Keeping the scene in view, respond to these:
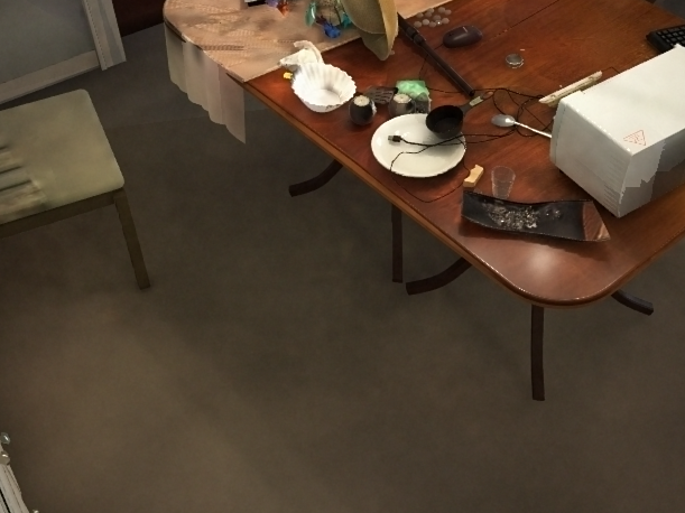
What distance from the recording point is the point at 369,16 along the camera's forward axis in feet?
8.575

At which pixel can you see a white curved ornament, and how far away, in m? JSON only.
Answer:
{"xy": [295, 59], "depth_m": 2.592}

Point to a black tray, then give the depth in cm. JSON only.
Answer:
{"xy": [494, 214], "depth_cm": 225.3}

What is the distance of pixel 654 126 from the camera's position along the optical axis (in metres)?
2.141

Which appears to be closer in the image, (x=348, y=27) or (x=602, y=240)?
(x=602, y=240)

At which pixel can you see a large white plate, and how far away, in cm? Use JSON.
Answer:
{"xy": [410, 164], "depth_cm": 238.9}

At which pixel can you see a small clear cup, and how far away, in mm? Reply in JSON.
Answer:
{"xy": [505, 176], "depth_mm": 2298}

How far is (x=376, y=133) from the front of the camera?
2425 mm

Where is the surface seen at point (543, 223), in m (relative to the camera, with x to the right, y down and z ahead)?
(0.435, -0.072, 2.228)

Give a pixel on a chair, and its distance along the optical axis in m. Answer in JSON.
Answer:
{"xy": [39, 142], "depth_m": 3.029}

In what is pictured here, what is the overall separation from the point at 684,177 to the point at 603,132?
0.261 m

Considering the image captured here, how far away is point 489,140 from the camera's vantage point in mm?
2411

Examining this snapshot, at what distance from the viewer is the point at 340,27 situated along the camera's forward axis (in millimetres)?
2773

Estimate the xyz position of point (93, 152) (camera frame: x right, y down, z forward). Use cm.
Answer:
(-72.4, -30.2, 299.0)

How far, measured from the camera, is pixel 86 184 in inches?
114.18

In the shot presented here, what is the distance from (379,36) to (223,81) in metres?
0.431

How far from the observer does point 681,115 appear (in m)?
2.158

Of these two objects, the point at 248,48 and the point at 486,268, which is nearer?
the point at 486,268

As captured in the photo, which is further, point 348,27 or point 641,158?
point 348,27

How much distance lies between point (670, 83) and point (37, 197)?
1.704 m

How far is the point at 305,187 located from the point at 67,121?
2.612ft

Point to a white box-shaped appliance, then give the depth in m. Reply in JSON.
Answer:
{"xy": [625, 160], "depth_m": 2.107}

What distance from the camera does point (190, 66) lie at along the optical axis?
9.261 feet
